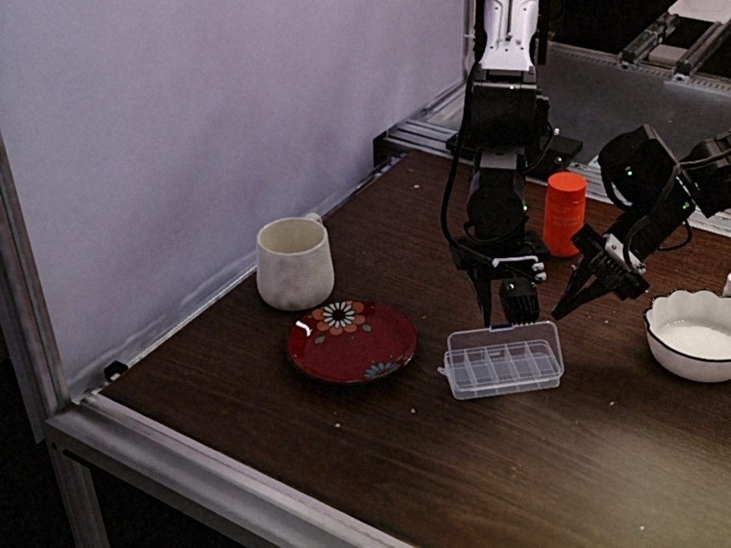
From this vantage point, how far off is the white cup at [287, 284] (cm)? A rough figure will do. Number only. 124
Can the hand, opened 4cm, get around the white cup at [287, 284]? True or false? False
